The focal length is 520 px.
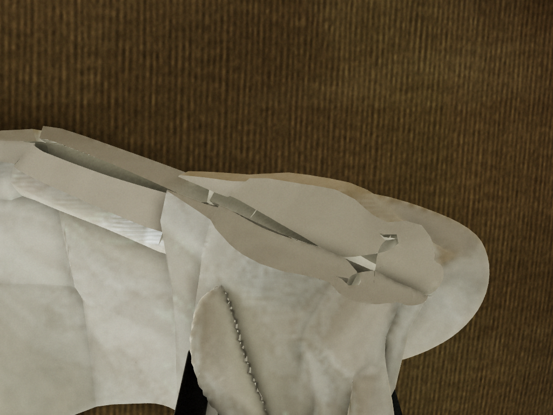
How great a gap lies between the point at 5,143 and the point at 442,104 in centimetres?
20.5

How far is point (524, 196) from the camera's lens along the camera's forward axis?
288 mm

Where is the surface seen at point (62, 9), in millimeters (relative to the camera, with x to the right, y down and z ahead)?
(-92, -85, 224)

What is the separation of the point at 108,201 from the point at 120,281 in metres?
0.036

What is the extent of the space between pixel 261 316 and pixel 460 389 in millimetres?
222

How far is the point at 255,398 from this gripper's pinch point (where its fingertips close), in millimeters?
20

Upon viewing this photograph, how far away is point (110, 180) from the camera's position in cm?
17.1

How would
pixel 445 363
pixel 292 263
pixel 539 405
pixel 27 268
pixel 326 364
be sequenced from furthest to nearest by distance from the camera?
pixel 539 405
pixel 445 363
pixel 27 268
pixel 292 263
pixel 326 364

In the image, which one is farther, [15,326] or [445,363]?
[445,363]

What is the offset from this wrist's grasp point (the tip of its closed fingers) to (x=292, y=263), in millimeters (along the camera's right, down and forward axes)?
(1, -31, -12)

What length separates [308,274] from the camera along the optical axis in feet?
0.394

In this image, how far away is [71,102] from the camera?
0.227m

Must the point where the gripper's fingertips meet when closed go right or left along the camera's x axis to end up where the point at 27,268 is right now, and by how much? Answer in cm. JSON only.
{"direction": "left", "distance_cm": 10.6}

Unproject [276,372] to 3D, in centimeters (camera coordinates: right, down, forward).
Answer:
(0.0, 3.7, 11.7)

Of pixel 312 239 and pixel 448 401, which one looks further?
pixel 448 401

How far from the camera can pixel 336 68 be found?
0.844 ft

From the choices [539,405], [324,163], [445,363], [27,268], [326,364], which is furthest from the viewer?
[539,405]

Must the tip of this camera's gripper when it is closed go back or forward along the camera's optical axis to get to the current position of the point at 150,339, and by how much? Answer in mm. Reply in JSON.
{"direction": "forward", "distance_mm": 71}

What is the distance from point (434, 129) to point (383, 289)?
178 mm

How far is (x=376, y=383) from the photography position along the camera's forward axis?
10.1 cm

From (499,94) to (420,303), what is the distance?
206mm

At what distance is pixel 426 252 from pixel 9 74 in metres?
0.191

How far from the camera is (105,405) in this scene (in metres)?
0.250

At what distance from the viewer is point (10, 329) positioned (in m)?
0.223

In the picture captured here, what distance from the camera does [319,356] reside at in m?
0.105

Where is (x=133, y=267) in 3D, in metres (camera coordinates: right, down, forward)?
(-0.051, 0.021, 0.184)

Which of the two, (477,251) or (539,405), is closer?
(477,251)
